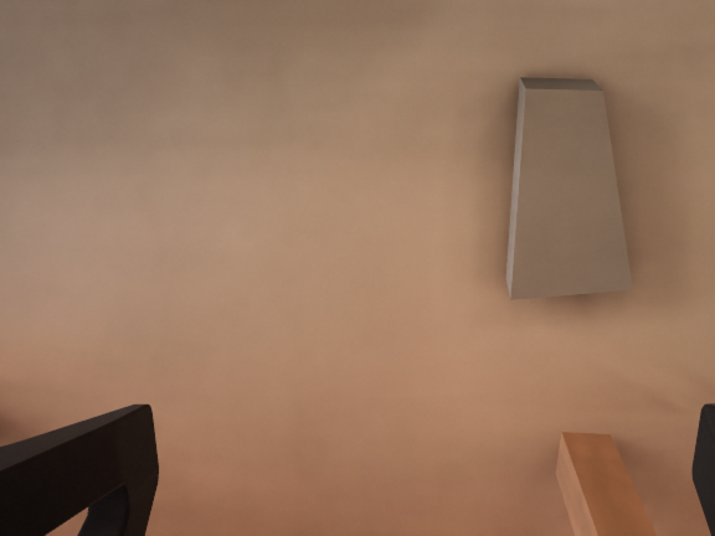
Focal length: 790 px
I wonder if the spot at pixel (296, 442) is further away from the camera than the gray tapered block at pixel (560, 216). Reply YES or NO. YES
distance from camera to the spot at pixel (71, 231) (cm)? 60.3 cm
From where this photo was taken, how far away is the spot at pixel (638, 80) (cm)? 54.2 cm
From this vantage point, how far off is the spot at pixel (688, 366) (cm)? 61.5 cm
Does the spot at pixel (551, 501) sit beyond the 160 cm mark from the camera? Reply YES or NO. NO
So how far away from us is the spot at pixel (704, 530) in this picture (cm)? 66.7 cm
